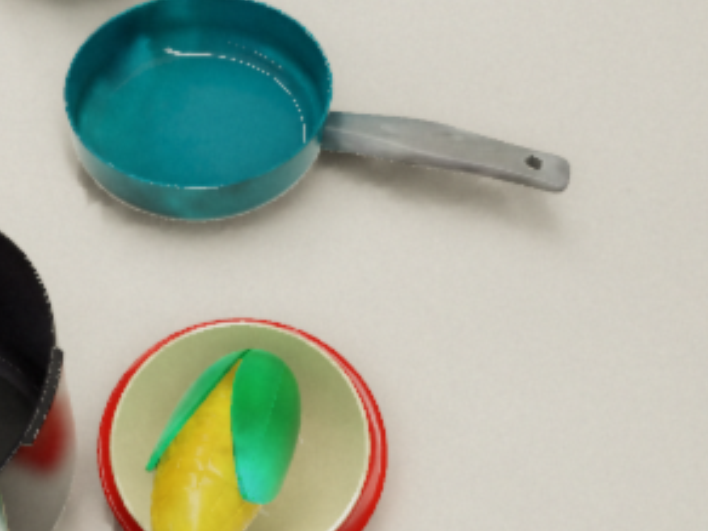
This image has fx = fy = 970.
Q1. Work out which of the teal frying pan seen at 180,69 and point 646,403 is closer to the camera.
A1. point 646,403

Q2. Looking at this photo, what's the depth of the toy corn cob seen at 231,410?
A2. ~0.283 m

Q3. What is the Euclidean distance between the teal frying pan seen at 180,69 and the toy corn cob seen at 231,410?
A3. ~0.214 m

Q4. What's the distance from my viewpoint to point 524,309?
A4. ~0.390 m

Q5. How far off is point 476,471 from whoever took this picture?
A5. ~0.349 m

